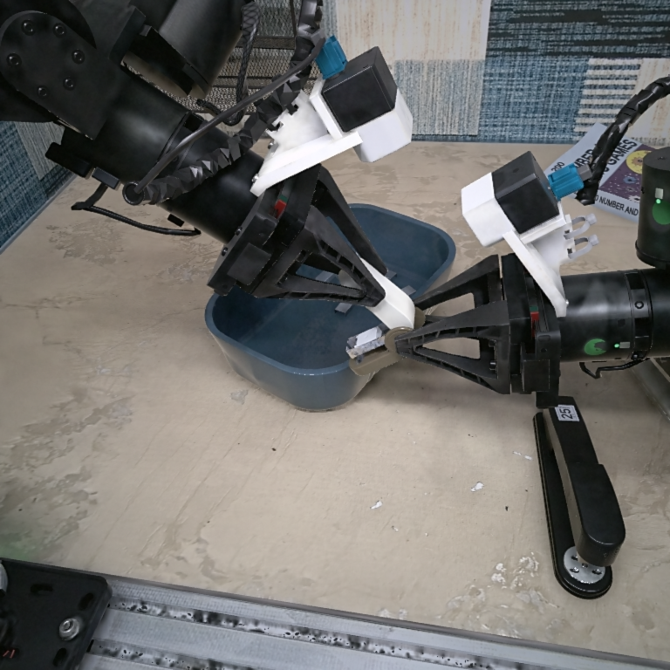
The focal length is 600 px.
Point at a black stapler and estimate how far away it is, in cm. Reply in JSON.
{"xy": [563, 457], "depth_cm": 43.0}
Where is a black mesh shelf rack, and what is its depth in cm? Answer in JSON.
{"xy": [281, 42], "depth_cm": 78.2}
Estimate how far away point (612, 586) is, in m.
0.41
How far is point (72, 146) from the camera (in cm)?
32.2
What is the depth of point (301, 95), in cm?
31.4
